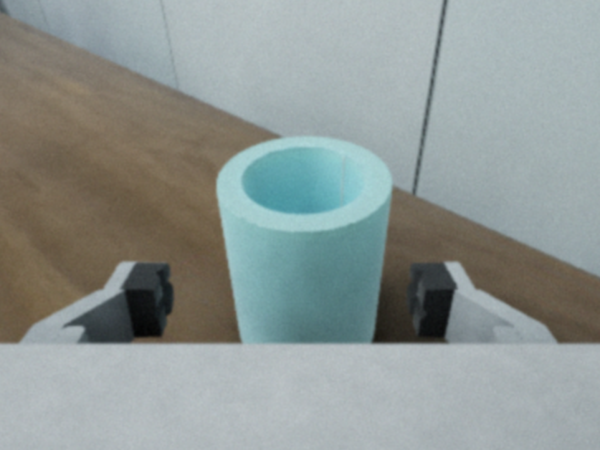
Q1. The spot at pixel column 329, row 134 from the light blue hollow cylinder located at column 319, row 290, distance?
A1. Estimated: 30.0 cm.

Q2. In terms of depth, which comes first from the camera: the light blue hollow cylinder located at column 319, row 290 or the spot at pixel column 119, row 58?
A2. Looks like the light blue hollow cylinder located at column 319, row 290.

Q3. Checking: how far is the spot at pixel column 329, row 134 from my camera right now?
A3. Its depth is about 43.5 cm.

Q4. what depth is the spot at pixel column 76, row 253 at
A4. I'd estimate 25.5 cm.

